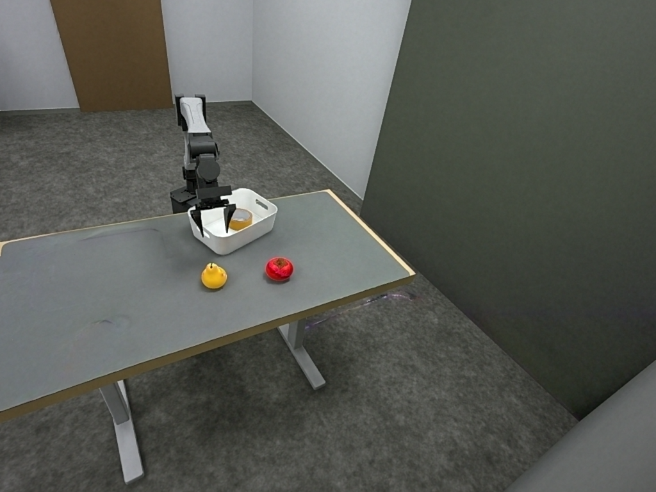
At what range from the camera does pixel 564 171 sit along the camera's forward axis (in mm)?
1599

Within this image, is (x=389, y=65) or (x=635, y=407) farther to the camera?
(x=389, y=65)

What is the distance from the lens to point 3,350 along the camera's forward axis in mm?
881

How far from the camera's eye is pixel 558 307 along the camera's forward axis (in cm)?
176.8

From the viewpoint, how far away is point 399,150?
2.42 meters

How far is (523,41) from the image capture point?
5.298ft

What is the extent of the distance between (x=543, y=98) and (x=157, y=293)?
1.74 m

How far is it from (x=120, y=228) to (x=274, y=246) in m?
0.54

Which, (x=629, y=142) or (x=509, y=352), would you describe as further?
(x=509, y=352)

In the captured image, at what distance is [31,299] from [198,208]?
20.08 inches

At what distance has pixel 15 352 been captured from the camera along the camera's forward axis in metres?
0.88

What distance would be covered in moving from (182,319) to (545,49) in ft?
5.83

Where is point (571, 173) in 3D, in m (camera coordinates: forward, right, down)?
(1.577, 1.058, -0.313)

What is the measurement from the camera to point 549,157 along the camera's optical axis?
1.64 meters

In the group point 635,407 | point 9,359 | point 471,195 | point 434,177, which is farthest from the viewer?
point 434,177

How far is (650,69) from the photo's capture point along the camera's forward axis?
1285 mm

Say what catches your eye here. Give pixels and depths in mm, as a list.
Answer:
- red persimmon (277,265): 1161 mm

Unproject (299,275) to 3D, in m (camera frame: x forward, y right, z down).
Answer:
(1.233, -0.097, 0.099)
